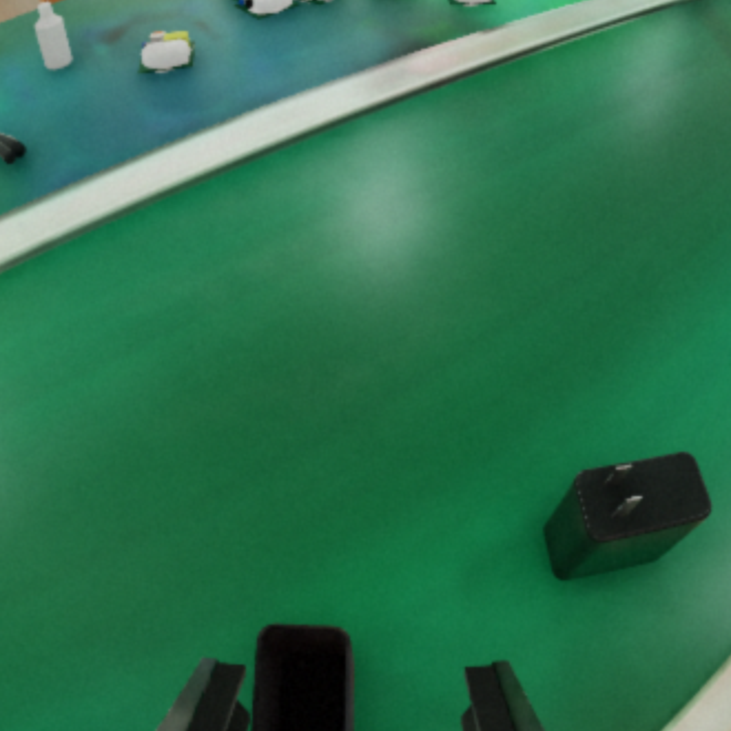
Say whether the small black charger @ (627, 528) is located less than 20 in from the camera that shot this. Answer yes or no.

Yes.

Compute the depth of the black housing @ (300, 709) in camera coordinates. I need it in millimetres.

233 mm.

